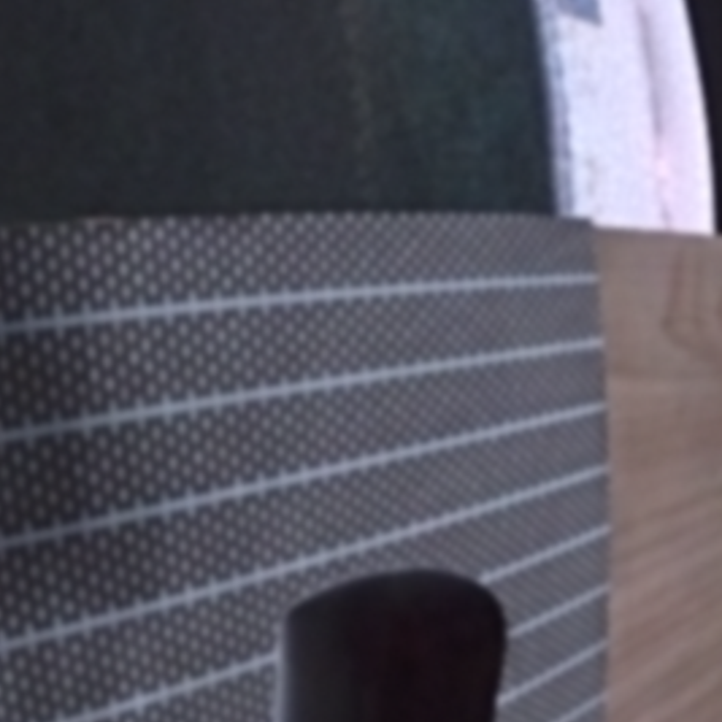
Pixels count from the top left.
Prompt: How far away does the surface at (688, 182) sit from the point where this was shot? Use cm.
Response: 142.9 centimetres

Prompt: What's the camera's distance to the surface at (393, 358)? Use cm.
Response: 13.5 centimetres

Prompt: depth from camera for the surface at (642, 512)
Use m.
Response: 0.189 metres

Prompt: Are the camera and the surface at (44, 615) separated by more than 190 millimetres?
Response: no

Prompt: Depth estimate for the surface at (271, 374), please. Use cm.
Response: 12.0 centimetres

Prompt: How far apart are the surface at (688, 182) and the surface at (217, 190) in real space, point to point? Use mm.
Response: 944 millimetres

